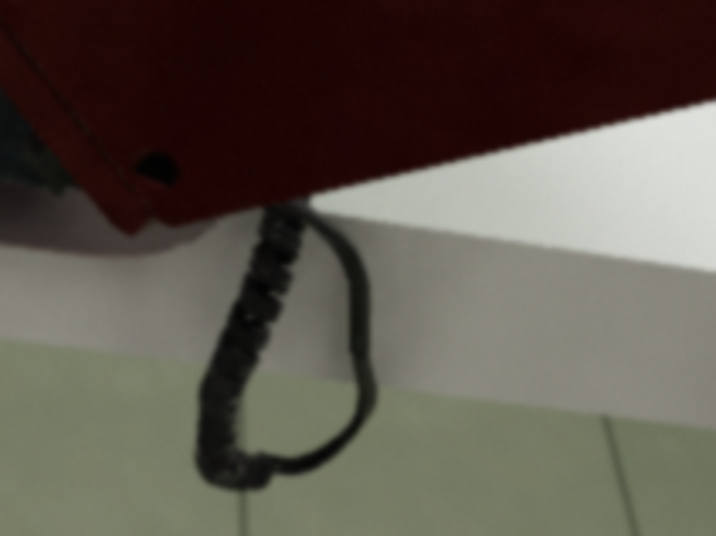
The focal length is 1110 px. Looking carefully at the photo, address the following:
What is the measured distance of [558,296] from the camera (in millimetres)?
290

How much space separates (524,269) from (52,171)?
176mm

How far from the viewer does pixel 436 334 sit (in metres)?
0.299

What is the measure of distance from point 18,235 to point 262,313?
0.180 feet

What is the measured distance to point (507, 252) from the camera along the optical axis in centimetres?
27.3

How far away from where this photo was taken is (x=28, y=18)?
0.101 m

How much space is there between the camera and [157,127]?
0.109 metres

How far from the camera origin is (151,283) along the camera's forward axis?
0.890 feet

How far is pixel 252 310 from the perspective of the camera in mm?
239

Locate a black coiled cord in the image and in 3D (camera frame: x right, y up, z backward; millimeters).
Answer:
[215,408], at (-34, -33, -262)

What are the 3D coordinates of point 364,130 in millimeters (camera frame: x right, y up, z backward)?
(0, 13, -106)

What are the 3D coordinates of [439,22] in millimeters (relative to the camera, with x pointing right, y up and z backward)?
(7, 21, -95)

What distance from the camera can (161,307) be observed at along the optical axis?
11.01 inches
